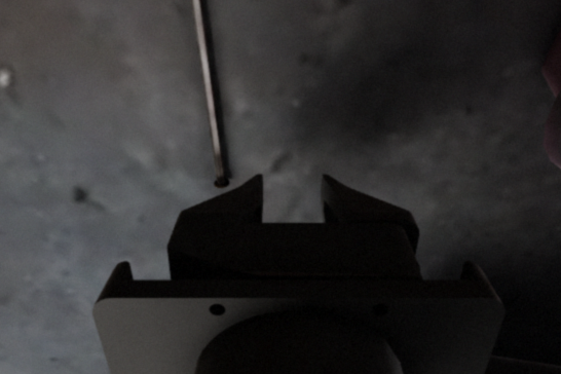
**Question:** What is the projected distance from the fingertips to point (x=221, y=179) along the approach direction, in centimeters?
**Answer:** About 1.7 cm.

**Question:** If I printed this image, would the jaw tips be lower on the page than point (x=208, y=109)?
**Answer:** Yes.

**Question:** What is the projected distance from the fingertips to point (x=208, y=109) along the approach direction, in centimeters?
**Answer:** About 1.7 cm.

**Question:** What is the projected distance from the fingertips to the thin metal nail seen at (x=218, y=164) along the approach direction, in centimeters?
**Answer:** About 1.7 cm.

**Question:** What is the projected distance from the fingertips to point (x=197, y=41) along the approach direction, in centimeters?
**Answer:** About 1.7 cm.

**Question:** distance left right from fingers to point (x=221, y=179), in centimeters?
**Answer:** 3.9 cm to the left.

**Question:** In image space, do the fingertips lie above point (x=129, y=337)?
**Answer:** Yes.

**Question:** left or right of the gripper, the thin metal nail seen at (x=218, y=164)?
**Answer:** Left.

